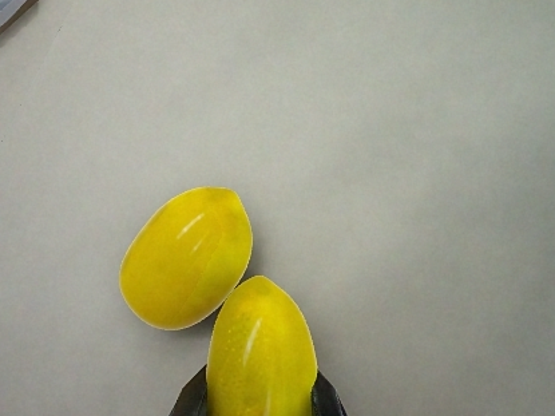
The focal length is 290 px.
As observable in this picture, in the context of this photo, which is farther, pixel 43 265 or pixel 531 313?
pixel 43 265

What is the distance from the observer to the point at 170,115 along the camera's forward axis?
0.20 meters

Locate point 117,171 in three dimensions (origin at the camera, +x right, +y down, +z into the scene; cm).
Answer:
(-10.9, -2.5, 19.5)

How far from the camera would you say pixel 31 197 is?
198 mm

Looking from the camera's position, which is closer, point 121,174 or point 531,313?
point 531,313

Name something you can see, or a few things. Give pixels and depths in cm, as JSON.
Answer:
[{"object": "yellow fruit", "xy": [273, 391], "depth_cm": 8.9}]

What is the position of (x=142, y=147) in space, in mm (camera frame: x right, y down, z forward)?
(-94, -42, 198)

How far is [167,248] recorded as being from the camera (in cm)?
11.7

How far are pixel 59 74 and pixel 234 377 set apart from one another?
272mm

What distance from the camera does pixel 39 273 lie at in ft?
0.59

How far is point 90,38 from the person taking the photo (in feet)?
0.79

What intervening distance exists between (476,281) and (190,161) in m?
0.17

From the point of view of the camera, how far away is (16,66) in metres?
0.24

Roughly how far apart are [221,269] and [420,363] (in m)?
0.10

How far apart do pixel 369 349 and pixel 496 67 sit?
18.1 cm

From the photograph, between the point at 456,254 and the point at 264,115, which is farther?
the point at 264,115

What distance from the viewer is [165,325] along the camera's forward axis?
0.432 feet

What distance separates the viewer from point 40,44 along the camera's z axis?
246 millimetres
